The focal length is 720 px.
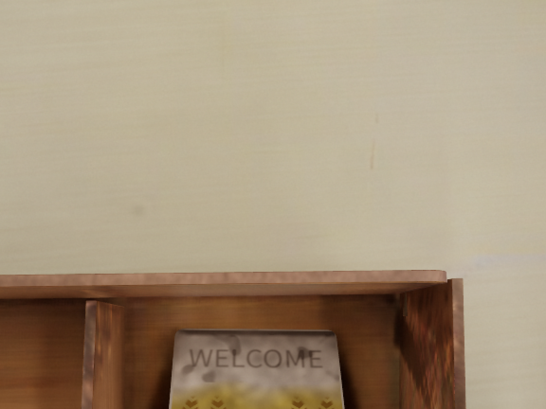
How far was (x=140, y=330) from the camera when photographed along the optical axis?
240 millimetres

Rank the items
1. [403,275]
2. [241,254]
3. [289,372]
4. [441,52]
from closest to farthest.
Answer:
1. [403,275]
2. [289,372]
3. [241,254]
4. [441,52]

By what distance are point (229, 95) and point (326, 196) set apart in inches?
2.61

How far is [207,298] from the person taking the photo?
0.792 feet

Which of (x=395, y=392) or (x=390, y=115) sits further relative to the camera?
(x=390, y=115)

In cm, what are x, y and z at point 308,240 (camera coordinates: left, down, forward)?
(-1.6, 1.7, 33.0)

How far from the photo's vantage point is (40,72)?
0.337 m

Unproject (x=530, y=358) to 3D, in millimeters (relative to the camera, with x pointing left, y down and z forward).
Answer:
(-115, 69, 326)

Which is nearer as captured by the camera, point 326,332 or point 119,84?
point 326,332

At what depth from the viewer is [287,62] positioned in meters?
0.344

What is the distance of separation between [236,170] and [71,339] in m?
0.123

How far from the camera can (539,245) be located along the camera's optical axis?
33.5 cm

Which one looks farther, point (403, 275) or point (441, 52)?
point (441, 52)

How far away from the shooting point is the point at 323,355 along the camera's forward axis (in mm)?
235

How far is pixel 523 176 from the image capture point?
1.116ft

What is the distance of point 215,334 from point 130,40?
0.167 metres

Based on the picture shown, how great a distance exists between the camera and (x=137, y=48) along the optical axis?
34.1cm

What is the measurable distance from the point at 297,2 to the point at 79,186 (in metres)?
0.137

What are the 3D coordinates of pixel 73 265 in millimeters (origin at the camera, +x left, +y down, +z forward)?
(90, 28, 322)

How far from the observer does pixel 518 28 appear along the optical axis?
0.353 metres

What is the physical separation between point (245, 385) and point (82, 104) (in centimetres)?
17.1

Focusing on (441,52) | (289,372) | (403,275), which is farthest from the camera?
(441,52)
